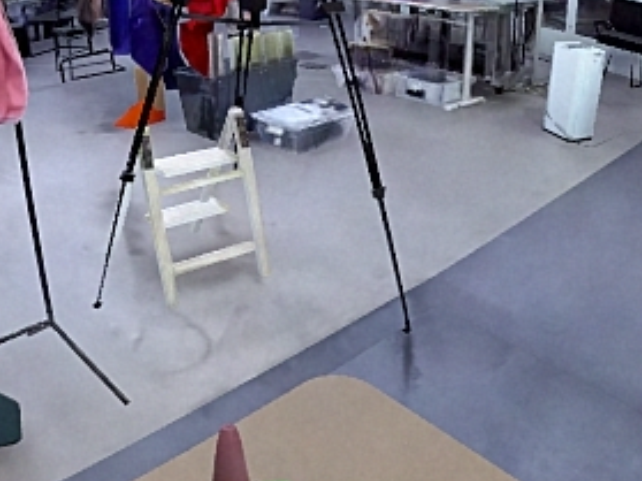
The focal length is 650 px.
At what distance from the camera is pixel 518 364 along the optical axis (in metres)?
1.973

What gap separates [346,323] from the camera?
2.134 meters

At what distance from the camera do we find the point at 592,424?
1739mm

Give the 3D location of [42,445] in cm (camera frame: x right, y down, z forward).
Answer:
(-72.9, 54.5, 156.2)

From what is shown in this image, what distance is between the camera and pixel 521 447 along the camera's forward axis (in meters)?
1.658

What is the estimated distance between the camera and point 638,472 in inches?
61.86

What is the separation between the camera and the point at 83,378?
5.962 ft

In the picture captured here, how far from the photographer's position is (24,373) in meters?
1.813

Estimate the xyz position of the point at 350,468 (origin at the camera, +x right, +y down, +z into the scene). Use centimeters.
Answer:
(2.4, 16.0, 44.4)

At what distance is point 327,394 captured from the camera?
513mm

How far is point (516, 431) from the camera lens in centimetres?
171.2
